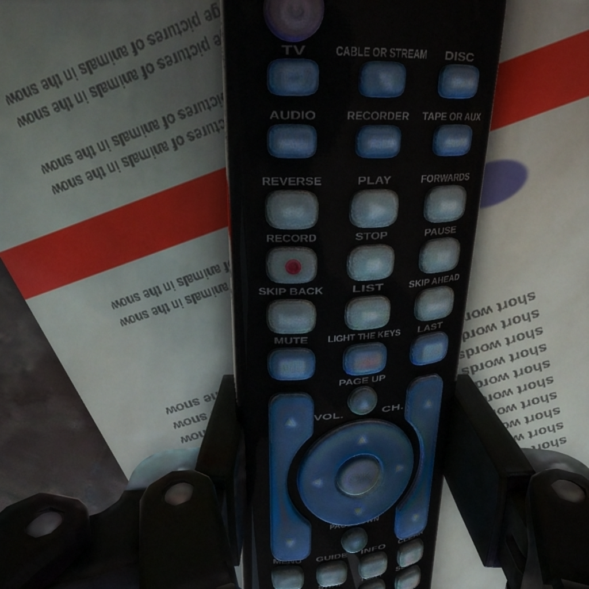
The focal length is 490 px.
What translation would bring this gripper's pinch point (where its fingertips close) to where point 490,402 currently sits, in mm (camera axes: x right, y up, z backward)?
(42, -2, -10)

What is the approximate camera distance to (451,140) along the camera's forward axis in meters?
0.08

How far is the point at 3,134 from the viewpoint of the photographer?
4.42 inches

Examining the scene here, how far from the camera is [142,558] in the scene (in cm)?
6.5

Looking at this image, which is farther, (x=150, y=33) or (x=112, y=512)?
(x=150, y=33)

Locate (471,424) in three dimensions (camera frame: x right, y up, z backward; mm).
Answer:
(35, -26, -98)

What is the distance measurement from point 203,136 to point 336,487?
8.2 centimetres

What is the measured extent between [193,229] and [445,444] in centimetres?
7.7

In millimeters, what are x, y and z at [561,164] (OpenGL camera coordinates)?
(62, 30, -114)

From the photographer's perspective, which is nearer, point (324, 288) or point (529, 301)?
point (324, 288)

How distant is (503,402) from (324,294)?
0.248ft

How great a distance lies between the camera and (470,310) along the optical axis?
126mm

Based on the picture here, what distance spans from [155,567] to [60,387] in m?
0.09

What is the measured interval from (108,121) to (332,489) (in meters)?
0.09

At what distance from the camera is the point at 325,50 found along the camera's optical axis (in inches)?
2.96

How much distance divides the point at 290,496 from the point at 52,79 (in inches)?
4.10

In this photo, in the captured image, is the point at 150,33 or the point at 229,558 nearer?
the point at 229,558

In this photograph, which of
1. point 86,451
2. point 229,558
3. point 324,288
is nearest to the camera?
point 229,558

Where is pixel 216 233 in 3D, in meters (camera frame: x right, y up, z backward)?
(-0.019, 0.015, -0.120)

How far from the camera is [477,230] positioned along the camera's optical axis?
0.392ft

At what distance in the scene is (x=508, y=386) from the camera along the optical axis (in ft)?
0.44

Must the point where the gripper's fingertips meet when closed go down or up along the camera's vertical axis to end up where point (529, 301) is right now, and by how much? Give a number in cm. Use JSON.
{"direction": "up", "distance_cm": 2.6}

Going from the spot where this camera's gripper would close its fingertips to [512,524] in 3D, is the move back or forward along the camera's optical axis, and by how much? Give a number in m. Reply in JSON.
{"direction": "back", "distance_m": 0.042}

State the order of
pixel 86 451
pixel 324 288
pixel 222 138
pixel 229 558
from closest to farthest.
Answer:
pixel 229 558 < pixel 324 288 < pixel 222 138 < pixel 86 451

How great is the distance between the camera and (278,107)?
0.08 m

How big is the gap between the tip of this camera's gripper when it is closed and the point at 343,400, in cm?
2.8

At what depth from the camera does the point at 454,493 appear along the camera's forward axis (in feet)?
0.35
